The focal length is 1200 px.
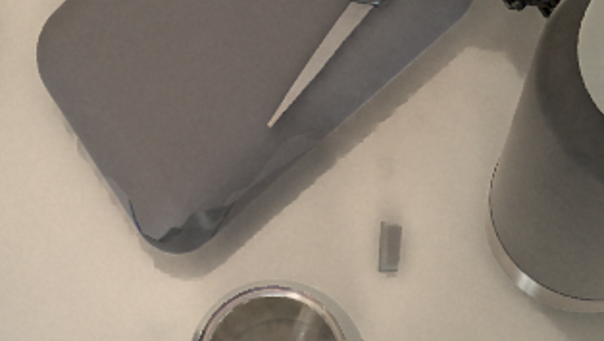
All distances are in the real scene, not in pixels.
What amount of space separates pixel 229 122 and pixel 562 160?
0.654 ft

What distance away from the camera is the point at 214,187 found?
576 mm

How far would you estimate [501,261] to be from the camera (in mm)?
596

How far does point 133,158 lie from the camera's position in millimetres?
579

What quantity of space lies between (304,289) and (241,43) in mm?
134

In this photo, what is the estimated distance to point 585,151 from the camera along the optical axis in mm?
411

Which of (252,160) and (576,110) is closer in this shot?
(576,110)

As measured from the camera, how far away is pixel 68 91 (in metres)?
0.60

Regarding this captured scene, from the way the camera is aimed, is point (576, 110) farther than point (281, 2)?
No

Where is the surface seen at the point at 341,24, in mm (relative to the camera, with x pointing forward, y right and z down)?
(587, 19, -71)

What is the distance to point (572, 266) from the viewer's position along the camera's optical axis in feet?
1.71

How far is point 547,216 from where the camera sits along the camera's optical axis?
1.590 feet

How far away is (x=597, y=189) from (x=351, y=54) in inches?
7.68

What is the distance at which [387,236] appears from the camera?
0.61 m

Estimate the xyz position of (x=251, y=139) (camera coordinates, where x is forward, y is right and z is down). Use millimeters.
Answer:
(579, -25, -15)
